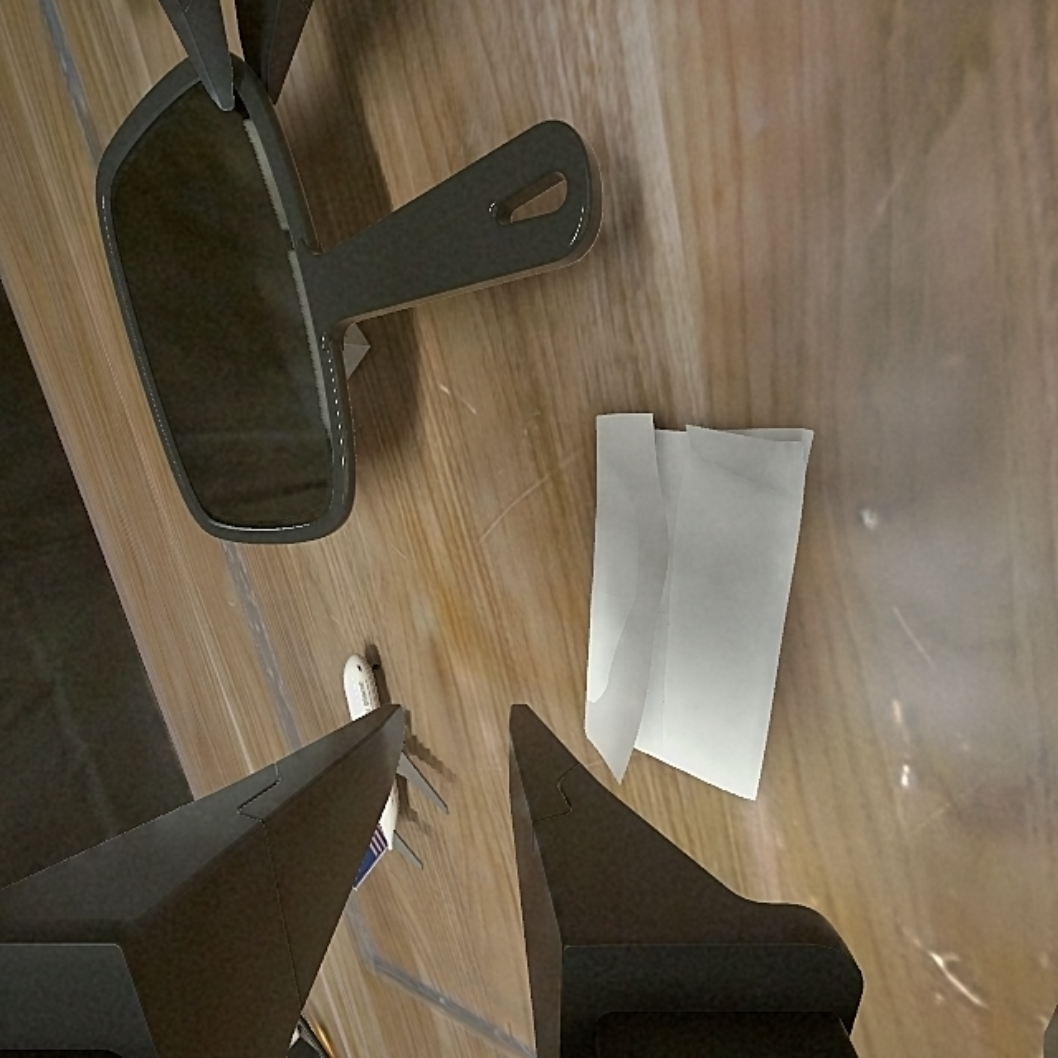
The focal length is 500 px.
<question>teleop here, will the white paper fit between the pads at 5.2 centimetres open?</question>
<answer>no</answer>
